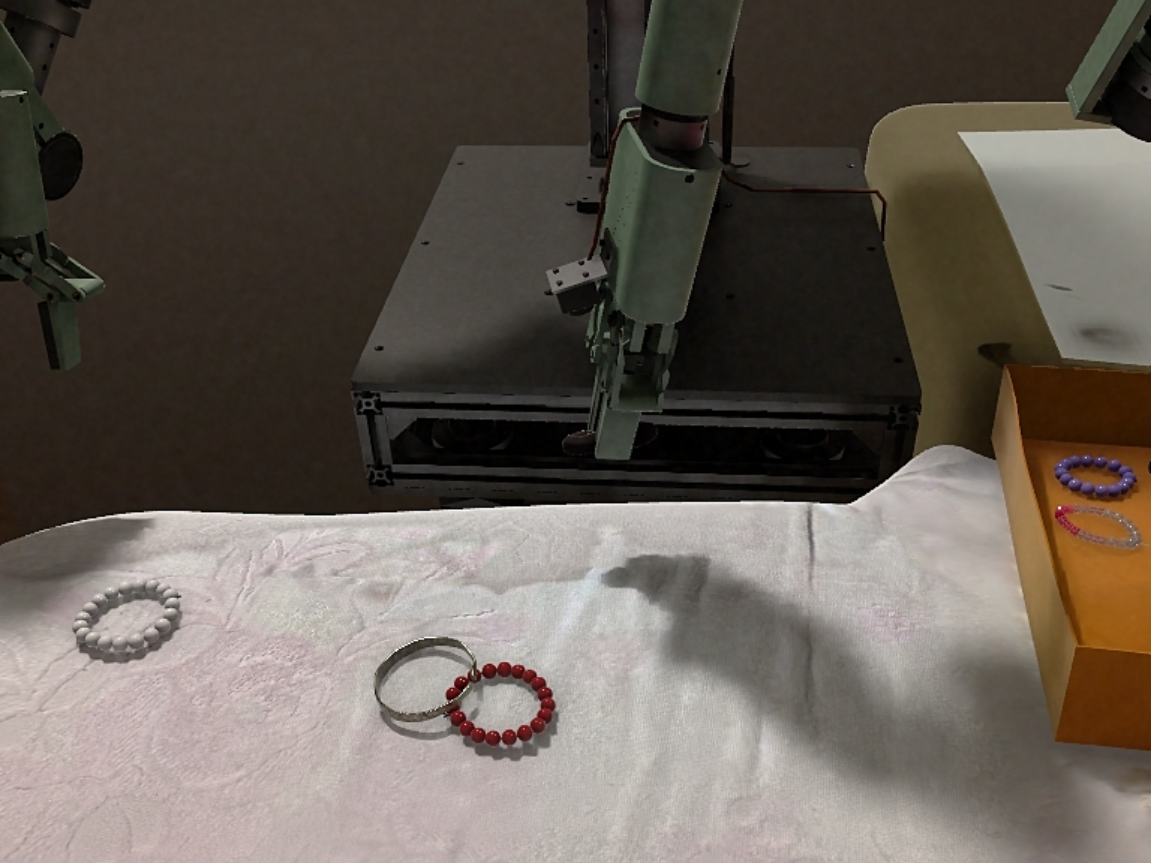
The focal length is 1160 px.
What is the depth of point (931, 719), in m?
0.659
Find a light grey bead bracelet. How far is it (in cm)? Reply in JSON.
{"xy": [170, 603], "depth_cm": 74.9}
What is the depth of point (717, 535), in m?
0.801
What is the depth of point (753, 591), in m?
0.748
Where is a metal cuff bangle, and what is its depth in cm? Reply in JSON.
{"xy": [451, 643], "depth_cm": 70.3}
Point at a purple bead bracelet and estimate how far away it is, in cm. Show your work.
Position in the image: (1129, 477)
Opposite edges: (1055, 476), (1135, 476)
Span in pixels = 1135 - 1055 = 80 px
True span: about 5.6 cm
Distance = focal length * true span / span in pixels = 1160 * 5.6 / 80 = 81.2 cm
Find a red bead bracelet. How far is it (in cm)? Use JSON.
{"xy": [475, 734], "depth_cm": 64.5}
